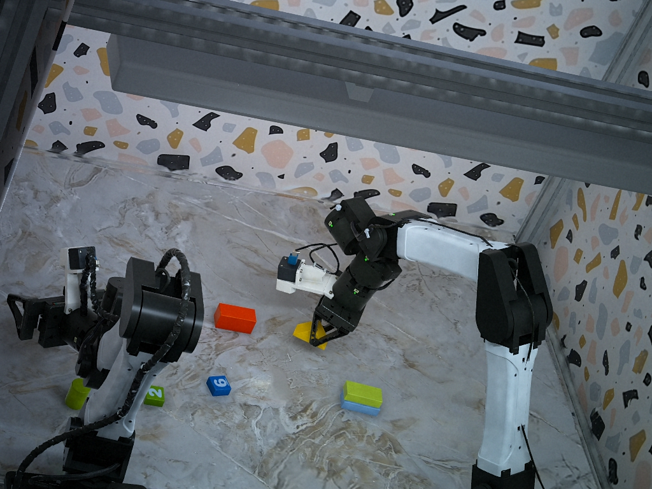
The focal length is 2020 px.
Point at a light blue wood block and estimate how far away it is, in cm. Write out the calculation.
Location: (346, 403)
Edges: (340, 397), (377, 415)
Span in the image = sqrt((377 - 340)**2 + (415 - 397)**2) = 41 px
Real span ~ 6.3 cm
Depth = focal length * real span / span in the image = 2020 * 6.3 / 41 = 310.4 cm
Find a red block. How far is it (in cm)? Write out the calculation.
Location: (231, 321)
Edges: (214, 314), (256, 322)
Span in the image = sqrt((256 - 214)**2 + (322 - 314)**2) = 43 px
Real span ~ 6.7 cm
Depth = focal length * real span / span in the image = 2020 * 6.7 / 43 = 314.7 cm
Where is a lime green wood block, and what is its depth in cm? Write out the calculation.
Location: (358, 396)
Edges: (343, 389), (381, 399)
Span in the image = sqrt((381 - 343)**2 + (399 - 389)**2) = 39 px
Real span ~ 6.1 cm
Depth = focal length * real span / span in the image = 2020 * 6.1 / 39 = 315.9 cm
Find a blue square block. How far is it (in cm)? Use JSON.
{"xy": [223, 388], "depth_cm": 299.8}
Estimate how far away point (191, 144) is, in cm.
337.1
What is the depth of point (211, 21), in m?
1.89
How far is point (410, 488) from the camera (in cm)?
300.9
